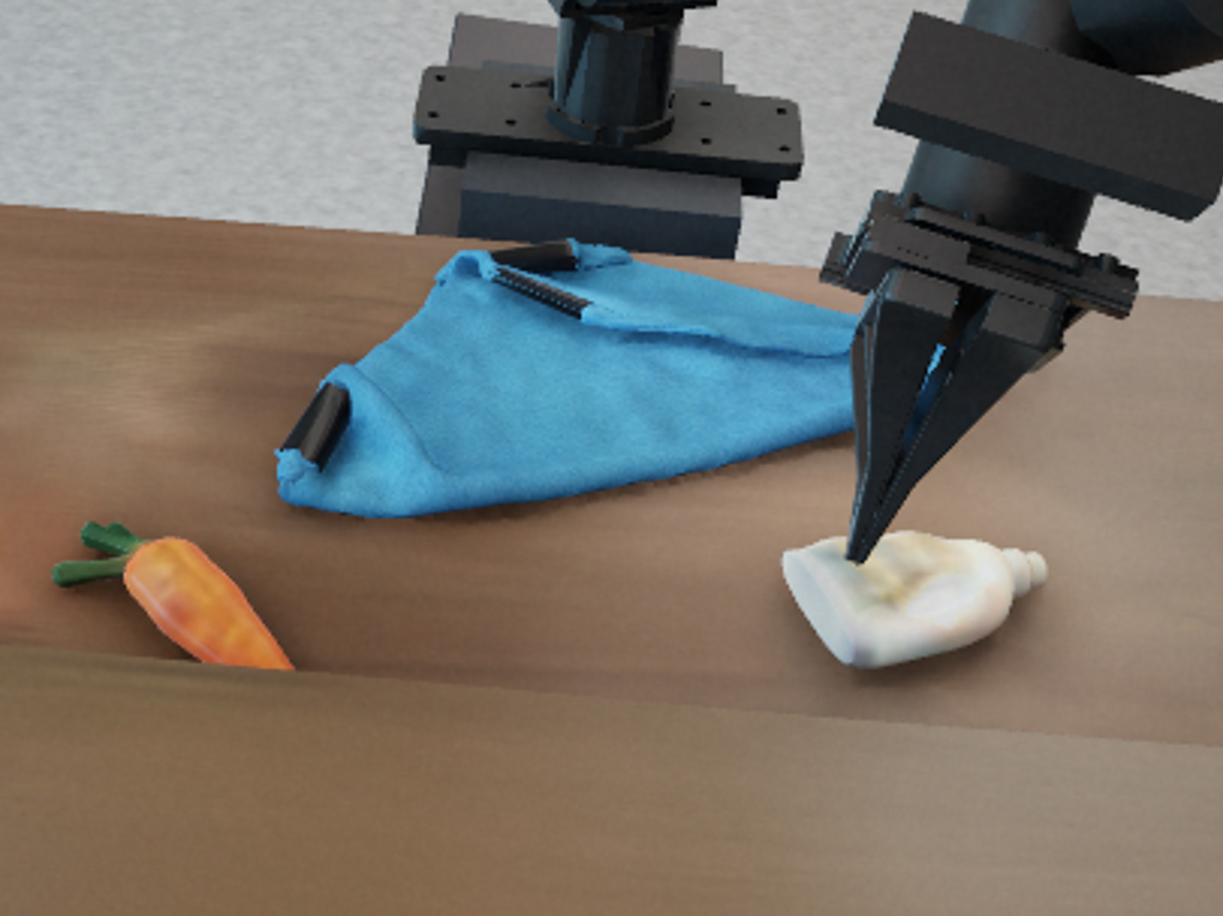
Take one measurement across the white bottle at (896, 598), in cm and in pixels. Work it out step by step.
Actual size ~ 9.6 cm
Opposite edges: (801, 607), (1042, 585)
Apparent size = sqrt((1042 - 801)**2 + (607 - 585)**2) = 242 px
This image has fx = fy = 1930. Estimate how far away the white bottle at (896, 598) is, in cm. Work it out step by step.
Depth = focal length * actual size / apparent size = 1930 * 9.6 / 242 = 76.6 cm
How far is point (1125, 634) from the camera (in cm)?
73.3
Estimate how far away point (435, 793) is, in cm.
49.5
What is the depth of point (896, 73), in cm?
51.2
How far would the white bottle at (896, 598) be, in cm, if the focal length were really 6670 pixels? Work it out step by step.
Depth = focal length * actual size / apparent size = 6670 * 9.6 / 242 = 264.6 cm
